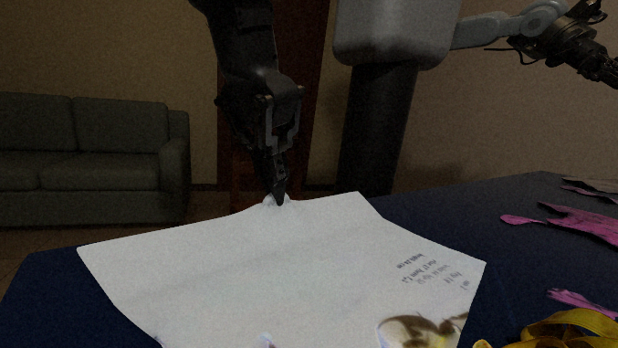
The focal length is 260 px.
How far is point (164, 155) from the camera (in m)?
1.72
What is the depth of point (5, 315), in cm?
16.7
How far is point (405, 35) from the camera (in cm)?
43.5
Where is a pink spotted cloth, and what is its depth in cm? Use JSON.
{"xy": [606, 235], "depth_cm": 34.1}
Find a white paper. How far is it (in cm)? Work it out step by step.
Location: (241, 284)
Edges: (104, 291), (476, 291)
Size in pixels = 476 − 104 = 372 px
True size ≈ 29.4 cm
Depth = focal length × true size / size in pixels = 260 × 29.4 / 372 = 20.5 cm
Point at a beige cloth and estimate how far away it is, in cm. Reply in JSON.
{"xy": [596, 184], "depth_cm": 66.3}
